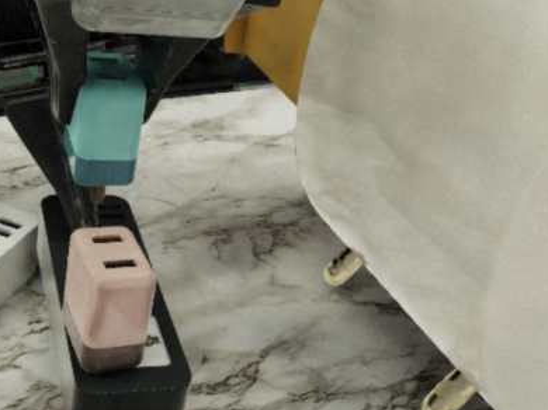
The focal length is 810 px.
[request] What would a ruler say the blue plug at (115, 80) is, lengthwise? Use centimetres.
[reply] 6.6 cm.
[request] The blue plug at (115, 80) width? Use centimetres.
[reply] 3.0 cm.
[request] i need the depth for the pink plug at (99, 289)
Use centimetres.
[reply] 30.6 cm.
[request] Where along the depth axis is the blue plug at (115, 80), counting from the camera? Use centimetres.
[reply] 32.7 cm.
